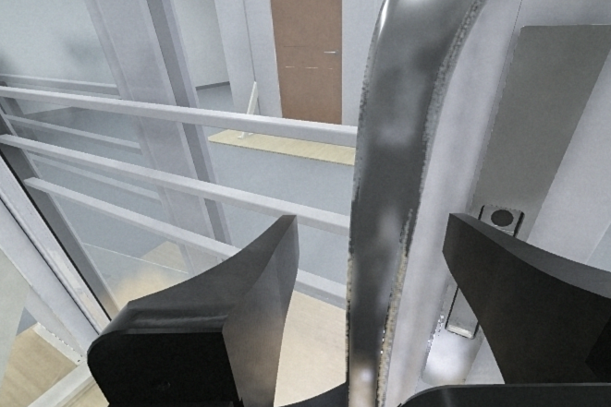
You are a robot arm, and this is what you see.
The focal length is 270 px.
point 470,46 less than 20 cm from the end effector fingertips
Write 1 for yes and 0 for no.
1

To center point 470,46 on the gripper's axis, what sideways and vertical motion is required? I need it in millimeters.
right by 36; up by 73

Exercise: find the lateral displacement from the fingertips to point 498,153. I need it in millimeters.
right by 52

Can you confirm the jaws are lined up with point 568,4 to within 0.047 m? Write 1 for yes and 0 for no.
0

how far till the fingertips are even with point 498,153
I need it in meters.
0.009

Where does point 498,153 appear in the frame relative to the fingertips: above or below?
above

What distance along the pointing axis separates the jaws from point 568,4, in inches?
0.2

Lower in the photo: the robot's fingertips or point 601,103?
the robot's fingertips

